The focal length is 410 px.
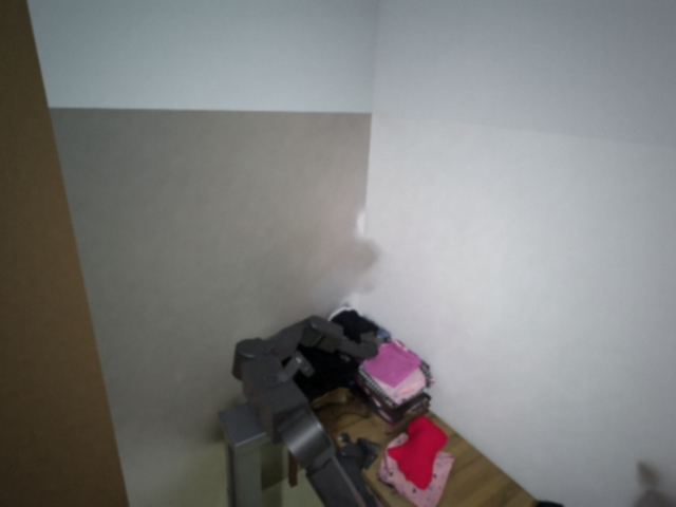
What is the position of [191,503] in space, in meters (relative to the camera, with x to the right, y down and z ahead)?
(-0.765, 1.307, 2.139)

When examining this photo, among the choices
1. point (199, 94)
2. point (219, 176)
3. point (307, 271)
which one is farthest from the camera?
point (307, 271)

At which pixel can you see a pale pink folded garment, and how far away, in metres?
[406,389], 1.792 metres

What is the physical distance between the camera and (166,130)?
4.931 feet

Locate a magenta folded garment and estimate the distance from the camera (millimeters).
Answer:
[397, 360], 1927 millimeters

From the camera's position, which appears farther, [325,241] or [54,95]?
[325,241]

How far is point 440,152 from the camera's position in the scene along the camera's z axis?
5.474 feet

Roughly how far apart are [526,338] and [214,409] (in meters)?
1.479

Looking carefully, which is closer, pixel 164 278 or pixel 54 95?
pixel 54 95

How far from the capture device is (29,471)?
162.4cm

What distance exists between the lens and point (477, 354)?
1.686 metres

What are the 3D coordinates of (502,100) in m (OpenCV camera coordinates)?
(0.566, -0.526, 1.408)

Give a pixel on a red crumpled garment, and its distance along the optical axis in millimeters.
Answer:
[417,458], 1522 millimeters

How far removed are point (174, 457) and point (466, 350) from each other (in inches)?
58.35

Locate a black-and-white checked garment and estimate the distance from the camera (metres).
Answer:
[424,365], 1.934 metres

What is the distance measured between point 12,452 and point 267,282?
1.172 metres

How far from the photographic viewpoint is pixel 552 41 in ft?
4.065

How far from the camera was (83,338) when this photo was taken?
157.7cm

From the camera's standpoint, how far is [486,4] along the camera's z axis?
1397 millimetres

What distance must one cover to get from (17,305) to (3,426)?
1.602 ft

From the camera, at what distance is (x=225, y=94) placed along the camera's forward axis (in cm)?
157.7
